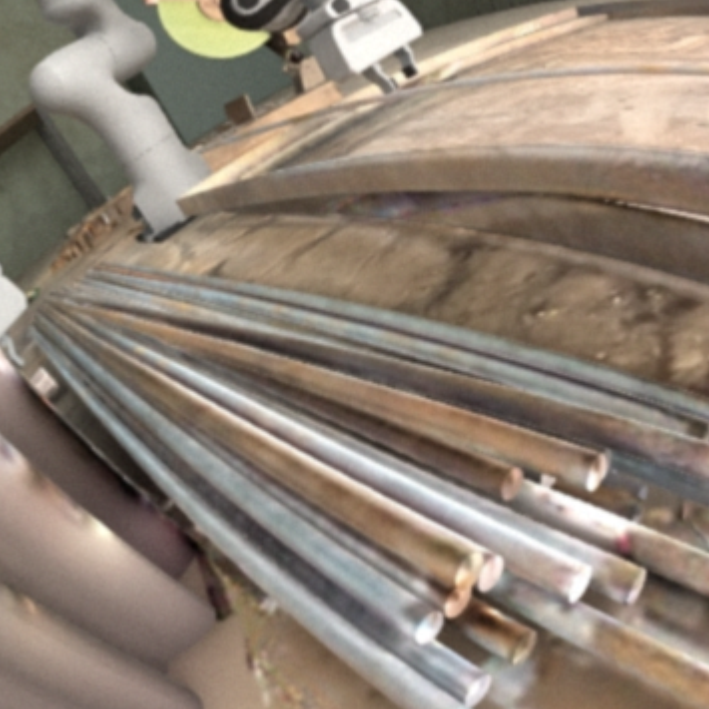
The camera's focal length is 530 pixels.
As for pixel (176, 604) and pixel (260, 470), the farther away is pixel (260, 470).
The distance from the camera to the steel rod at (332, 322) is 30.3 centimetres.
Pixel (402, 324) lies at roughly 28.3 centimetres from the camera.
